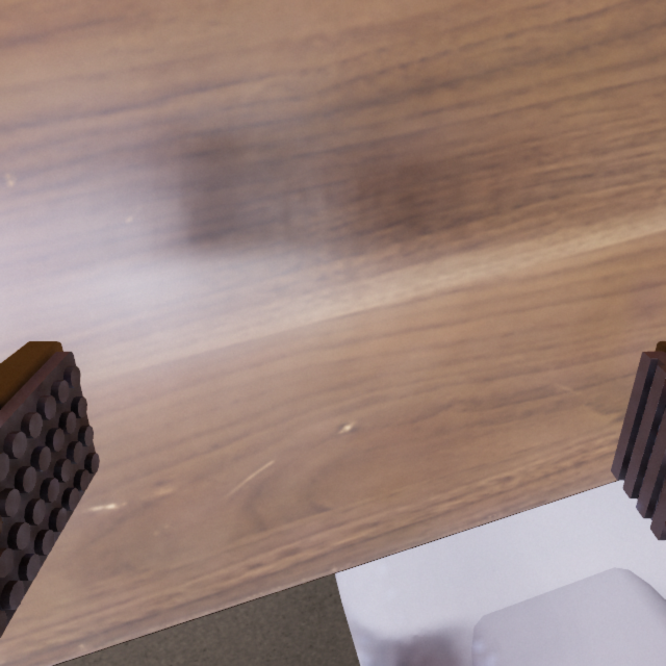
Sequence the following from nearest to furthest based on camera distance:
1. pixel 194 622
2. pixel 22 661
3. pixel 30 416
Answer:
pixel 30 416
pixel 22 661
pixel 194 622

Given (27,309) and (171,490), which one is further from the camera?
(171,490)

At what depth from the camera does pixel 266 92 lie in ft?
0.561

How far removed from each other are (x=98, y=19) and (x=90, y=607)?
0.660 ft

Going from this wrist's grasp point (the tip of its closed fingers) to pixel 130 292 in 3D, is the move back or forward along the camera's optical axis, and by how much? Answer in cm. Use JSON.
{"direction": "forward", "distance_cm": 8.3}

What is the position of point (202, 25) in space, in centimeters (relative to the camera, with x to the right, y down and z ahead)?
(-3.8, -8.8, 16.2)

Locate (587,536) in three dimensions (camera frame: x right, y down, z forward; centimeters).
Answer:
(22.1, 17.7, 48.9)

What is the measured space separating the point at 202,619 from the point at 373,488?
125.6cm

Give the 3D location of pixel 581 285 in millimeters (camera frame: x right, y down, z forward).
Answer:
(95, -18, 215)

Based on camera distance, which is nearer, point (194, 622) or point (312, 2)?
point (312, 2)

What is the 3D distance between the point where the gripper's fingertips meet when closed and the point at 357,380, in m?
0.110

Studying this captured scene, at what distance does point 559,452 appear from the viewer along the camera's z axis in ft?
0.782

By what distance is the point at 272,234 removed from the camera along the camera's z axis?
185 millimetres

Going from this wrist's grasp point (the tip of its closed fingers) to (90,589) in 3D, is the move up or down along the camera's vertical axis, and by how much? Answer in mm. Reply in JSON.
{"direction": "down", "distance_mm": 90}

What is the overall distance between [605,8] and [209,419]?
0.192 metres

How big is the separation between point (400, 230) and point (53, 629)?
197 millimetres

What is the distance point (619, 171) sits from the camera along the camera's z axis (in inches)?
8.03

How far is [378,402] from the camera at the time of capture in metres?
0.212

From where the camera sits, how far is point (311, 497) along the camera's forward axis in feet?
0.720

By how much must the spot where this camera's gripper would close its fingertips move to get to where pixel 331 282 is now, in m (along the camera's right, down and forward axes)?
(-0.004, -0.024, 0.096)

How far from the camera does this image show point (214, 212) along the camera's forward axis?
0.179m

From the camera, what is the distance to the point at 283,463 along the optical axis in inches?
8.35

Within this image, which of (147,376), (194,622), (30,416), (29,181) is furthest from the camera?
(194,622)

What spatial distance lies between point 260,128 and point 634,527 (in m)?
0.485

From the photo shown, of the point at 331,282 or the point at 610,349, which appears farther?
the point at 610,349

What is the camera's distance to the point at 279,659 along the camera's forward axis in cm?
137.0

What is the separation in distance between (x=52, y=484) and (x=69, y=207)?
0.390 ft
